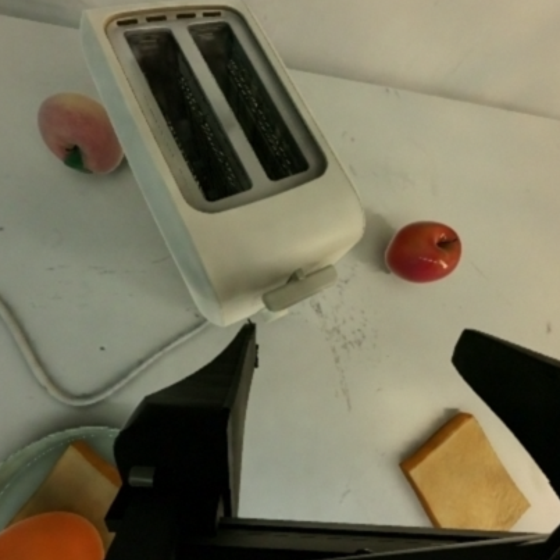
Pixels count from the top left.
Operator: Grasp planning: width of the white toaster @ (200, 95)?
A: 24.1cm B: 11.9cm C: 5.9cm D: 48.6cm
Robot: B
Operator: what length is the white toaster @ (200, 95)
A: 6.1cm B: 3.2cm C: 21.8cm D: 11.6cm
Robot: C
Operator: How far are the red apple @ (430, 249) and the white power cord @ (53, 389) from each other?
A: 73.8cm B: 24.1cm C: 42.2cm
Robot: C
